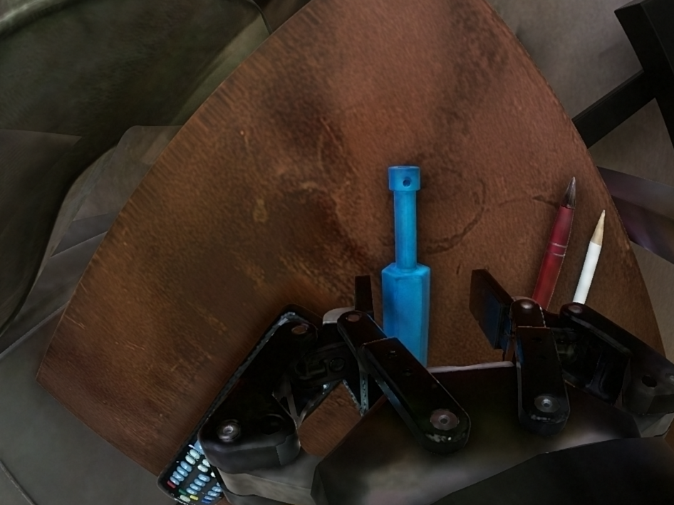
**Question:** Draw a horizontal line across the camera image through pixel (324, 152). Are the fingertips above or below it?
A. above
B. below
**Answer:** B.

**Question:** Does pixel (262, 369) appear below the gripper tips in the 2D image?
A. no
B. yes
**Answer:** B.

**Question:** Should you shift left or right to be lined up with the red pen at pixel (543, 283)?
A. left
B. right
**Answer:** B.

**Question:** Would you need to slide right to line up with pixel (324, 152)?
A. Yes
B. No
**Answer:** B.

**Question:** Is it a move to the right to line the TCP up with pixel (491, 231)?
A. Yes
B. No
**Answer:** A.

